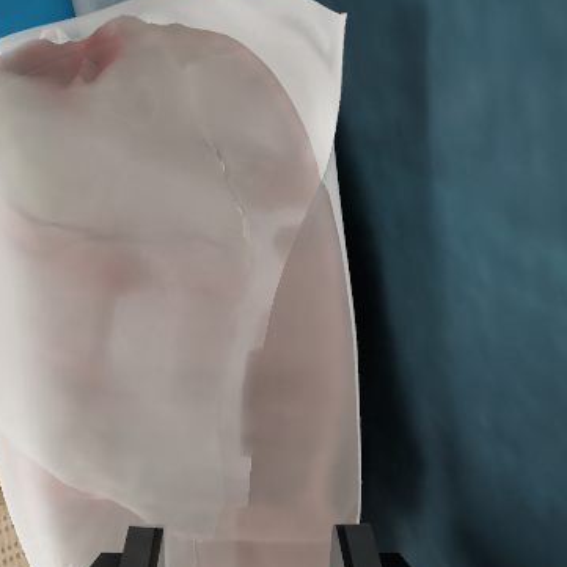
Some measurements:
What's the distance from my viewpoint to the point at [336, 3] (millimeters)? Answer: Looks like 116 mm.
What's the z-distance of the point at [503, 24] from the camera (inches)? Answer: 3.3 in or so.
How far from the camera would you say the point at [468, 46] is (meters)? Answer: Depth: 0.089 m.
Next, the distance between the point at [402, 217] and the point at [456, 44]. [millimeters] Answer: Looks like 33 mm.
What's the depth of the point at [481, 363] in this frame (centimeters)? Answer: Its depth is about 11.0 cm.
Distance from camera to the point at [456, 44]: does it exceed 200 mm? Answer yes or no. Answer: No.
